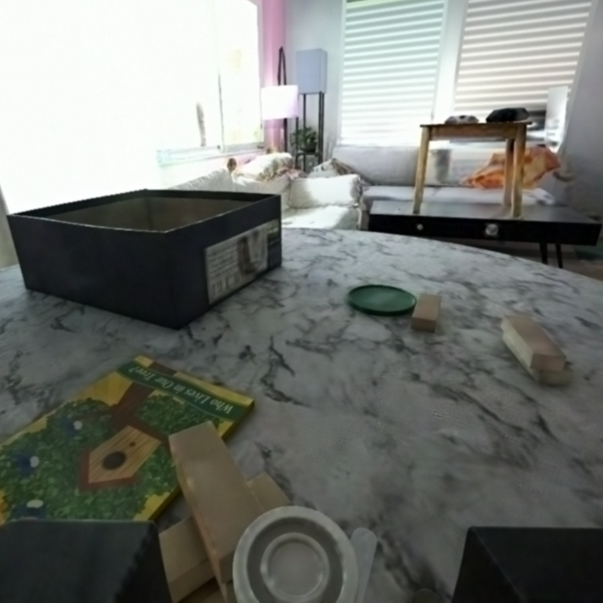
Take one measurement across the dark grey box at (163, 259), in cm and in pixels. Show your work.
Actual size ≈ 39.3 cm
Endpoints: (17, 259), (281, 259)
Size in pixels = 281 - 17 = 264 px
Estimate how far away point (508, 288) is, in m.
0.532
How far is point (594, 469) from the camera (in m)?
0.253
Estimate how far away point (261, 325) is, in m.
0.455
